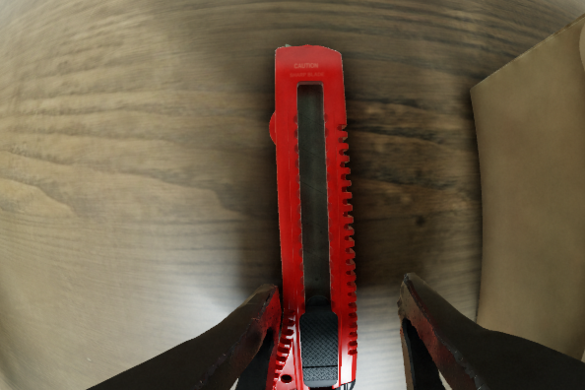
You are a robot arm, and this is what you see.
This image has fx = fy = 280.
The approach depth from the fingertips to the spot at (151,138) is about 3 centimetres.
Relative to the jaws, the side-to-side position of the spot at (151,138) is 8 centimetres to the left.
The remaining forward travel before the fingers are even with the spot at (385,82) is 4 centimetres.
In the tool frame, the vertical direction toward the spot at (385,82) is up.
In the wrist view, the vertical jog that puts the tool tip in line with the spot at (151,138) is 5 centimetres up.
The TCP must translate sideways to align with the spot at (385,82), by 2 centimetres to the right.
